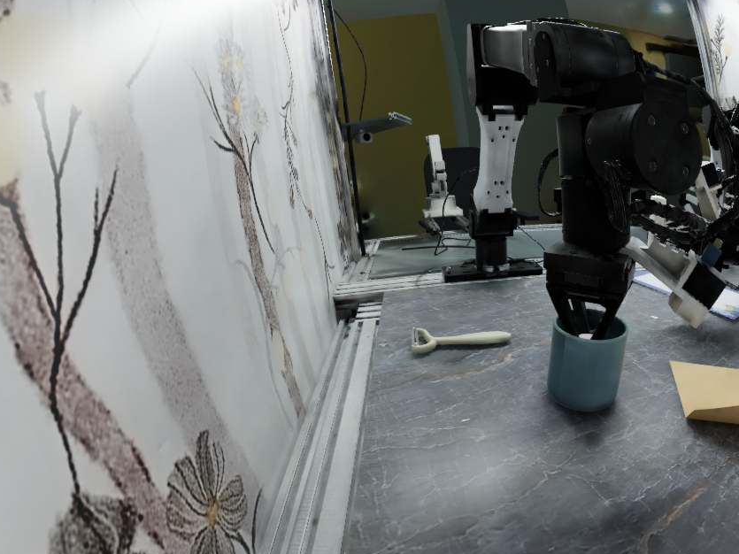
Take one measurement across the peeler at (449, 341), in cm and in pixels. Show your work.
True size ≈ 10.0 cm
Edges: (411, 340), (490, 343)
Apparent size = √((490 − 411)² + (343 − 340)²) = 79 px
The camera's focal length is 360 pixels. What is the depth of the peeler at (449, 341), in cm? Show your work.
Depth = focal length × true size ÷ apparent size = 360 × 10.0 ÷ 79 = 45.6 cm
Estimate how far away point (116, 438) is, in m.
0.144
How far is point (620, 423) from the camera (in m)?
0.264
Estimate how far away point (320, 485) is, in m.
0.300
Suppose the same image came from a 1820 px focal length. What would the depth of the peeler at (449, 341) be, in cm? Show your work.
Depth = focal length × true size ÷ apparent size = 1820 × 10.0 ÷ 79 = 230.4 cm
